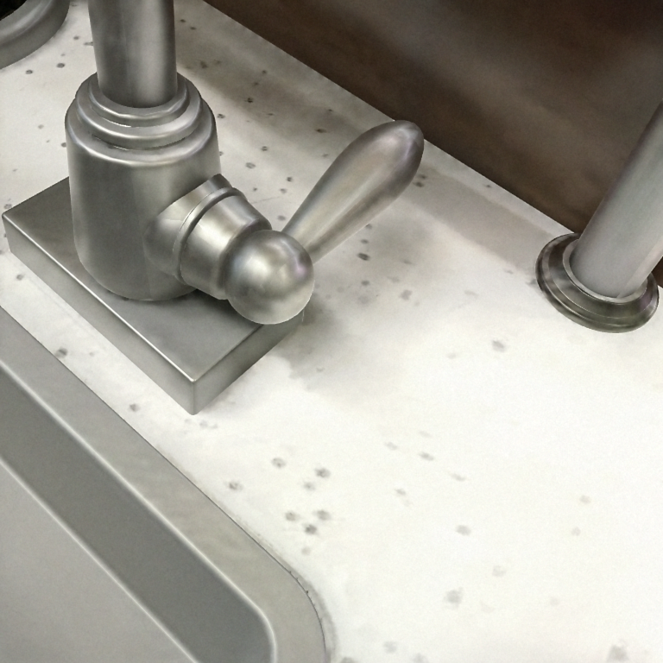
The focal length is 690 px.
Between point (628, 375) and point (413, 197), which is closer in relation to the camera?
point (628, 375)

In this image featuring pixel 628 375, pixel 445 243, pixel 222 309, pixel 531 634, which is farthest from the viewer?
pixel 445 243

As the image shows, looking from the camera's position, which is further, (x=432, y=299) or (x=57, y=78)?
(x=57, y=78)

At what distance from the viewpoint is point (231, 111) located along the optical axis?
0.29m

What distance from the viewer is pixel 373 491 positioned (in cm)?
20.0

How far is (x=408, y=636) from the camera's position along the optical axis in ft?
0.58

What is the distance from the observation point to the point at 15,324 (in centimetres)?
21.4

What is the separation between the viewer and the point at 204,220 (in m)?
0.18

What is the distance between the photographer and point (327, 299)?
0.24m

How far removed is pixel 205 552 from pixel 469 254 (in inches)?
5.72

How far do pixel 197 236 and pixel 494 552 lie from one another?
11.9 cm

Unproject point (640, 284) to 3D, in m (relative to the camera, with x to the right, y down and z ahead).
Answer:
(0.110, -0.017, 0.246)

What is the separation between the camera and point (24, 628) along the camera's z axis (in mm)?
226

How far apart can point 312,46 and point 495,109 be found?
0.09 m

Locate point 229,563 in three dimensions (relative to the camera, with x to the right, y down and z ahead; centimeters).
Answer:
(-2.7, 6.0, 18.0)

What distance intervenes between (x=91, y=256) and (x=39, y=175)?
8.2 centimetres

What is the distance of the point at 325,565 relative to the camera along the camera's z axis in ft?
0.61
